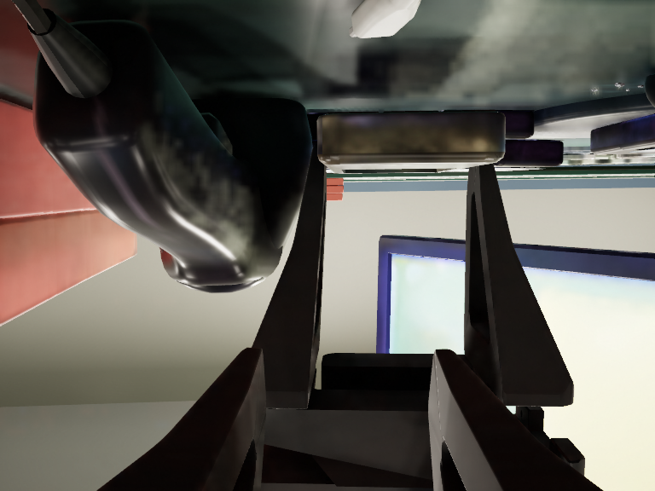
Along the viewing direction, how far away is the black phone at [356, 140]? Measure in millimetres.
171 millimetres
What distance separates the black barcode scanner at [202, 226] from the camera? Measure in millimetres.
190 millimetres
Depth comparison between the point at [482, 15] and the point at [594, 269]: which is farther?
The point at [594, 269]
What's the length of the vector from the black barcode scanner at [202, 226] to the black phone at [356, 140]? Measure in millimetres.
50 millimetres
What depth would a depth sensor at the camera report for the point at [421, 338]? Measure in millimetres.
487 millimetres
